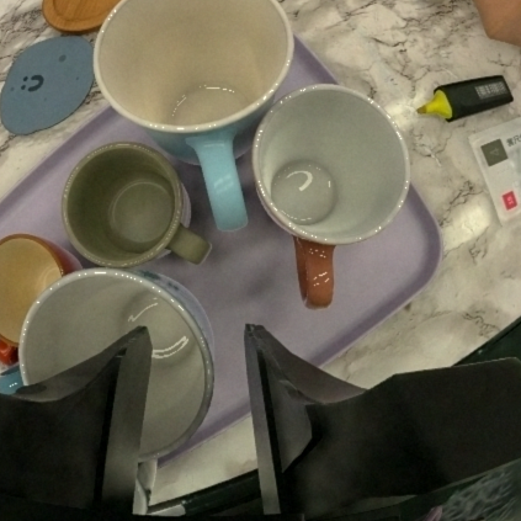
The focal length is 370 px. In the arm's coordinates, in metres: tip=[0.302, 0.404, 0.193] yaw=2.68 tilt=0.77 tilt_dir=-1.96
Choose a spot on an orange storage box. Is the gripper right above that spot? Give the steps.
Orange storage box: at (519, 5)
Spot straight below the gripper: (217, 296)
Gap right in the picture ~ 0.234 m
Gap up in the picture ~ 0.220 m
Picture right, in the arm's axes = (cos(yaw), sin(yaw)) = (cos(2.68), sin(2.68)) = (-0.895, 0.445)
Picture up, in the arm's axes = (-sin(yaw), cos(yaw)) = (-0.445, -0.895)
Move = gap right * picture right + gap up * picture up = 0.234 * (-0.895, 0.445) + 0.220 * (-0.445, -0.895) = (-0.307, -0.093) m
New position = tip + move = (0.302, 0.404) + (-0.307, -0.093) = (-0.005, 0.311) m
Length of the move = sqrt((-0.307)**2 + (-0.093)**2) = 0.321 m
Lined up (within 0.02 m)? 0.321 >= 0.02, so no
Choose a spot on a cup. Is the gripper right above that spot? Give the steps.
Cup: at (322, 152)
Spot straight below the gripper: (217, 296)
Gap right in the picture ~ 0.064 m
Gap up in the picture ~ 0.087 m
Picture right, in the arm's axes = (cos(yaw), sin(yaw)) = (cos(2.68), sin(2.68)) = (-0.895, 0.445)
Picture up, in the arm's axes = (-sin(yaw), cos(yaw)) = (-0.445, -0.895)
Move = gap right * picture right + gap up * picture up = 0.064 * (-0.895, 0.445) + 0.087 * (-0.445, -0.895) = (-0.096, -0.049) m
New position = tip + move = (0.302, 0.404) + (-0.096, -0.049) = (0.206, 0.355) m
Length of the move = sqrt((-0.096)**2 + (-0.049)**2) = 0.108 m
Lined up (within 0.02 m)? 0.108 >= 0.02, so no
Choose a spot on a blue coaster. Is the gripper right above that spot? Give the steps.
Blue coaster: at (62, 83)
Spot straight below the gripper: (217, 296)
Gap right in the picture ~ -0.115 m
Gap up in the picture ~ 0.159 m
Picture right, in the arm's axes = (cos(yaw), sin(yaw)) = (cos(2.68), sin(2.68)) = (-0.895, 0.445)
Picture up, in the arm's axes = (-sin(yaw), cos(yaw)) = (-0.445, -0.895)
Move = gap right * picture right + gap up * picture up = -0.115 * (-0.895, 0.445) + 0.159 * (-0.445, -0.895) = (0.032, -0.193) m
New position = tip + move = (0.302, 0.404) + (0.032, -0.193) = (0.334, 0.211) m
Length of the move = sqrt(0.032**2 + (-0.193)**2) = 0.196 m
Lined up (within 0.02 m)? 0.196 >= 0.02, so no
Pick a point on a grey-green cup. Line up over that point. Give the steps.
Grey-green cup: at (117, 189)
Spot straight below the gripper: (217, 296)
Gap right in the picture ~ -0.063 m
Gap up in the picture ~ 0.071 m
Picture right, in the arm's axes = (cos(yaw), sin(yaw)) = (cos(2.68), sin(2.68)) = (-0.895, 0.445)
Picture up, in the arm's axes = (-sin(yaw), cos(yaw)) = (-0.445, -0.895)
Move = gap right * picture right + gap up * picture up = -0.063 * (-0.895, 0.445) + 0.071 * (-0.445, -0.895) = (0.025, -0.092) m
New position = tip + move = (0.302, 0.404) + (0.025, -0.092) = (0.327, 0.312) m
Length of the move = sqrt(0.025**2 + (-0.092)**2) = 0.095 m
Lined up before the move (within 0.02 m)? 0.095 >= 0.02, so no
